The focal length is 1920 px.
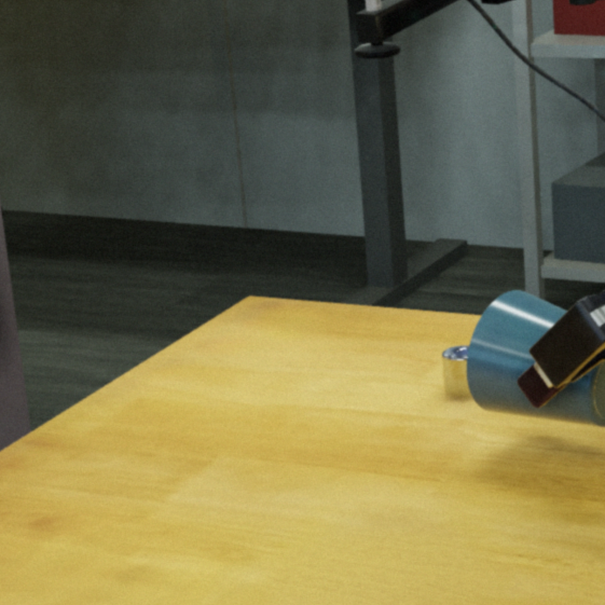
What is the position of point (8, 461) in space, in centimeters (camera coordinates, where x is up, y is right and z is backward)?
(-10.2, -19.0, -124.9)

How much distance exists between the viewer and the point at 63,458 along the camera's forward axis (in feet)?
4.083

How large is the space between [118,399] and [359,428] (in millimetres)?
189

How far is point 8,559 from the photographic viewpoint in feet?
3.628

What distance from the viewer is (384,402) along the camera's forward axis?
1.292m

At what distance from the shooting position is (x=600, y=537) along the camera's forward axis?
3.498 feet

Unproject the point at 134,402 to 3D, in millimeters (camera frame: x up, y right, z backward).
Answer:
(-69, -116, -1332)

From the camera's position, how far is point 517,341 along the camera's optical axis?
3.763 ft

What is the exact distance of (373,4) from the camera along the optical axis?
1.517 metres

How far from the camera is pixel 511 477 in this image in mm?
1156

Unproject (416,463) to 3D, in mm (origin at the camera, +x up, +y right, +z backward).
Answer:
(-99, 71, -1189)

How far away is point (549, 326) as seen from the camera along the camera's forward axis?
1145 mm

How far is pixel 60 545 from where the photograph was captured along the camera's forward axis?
3.668 feet
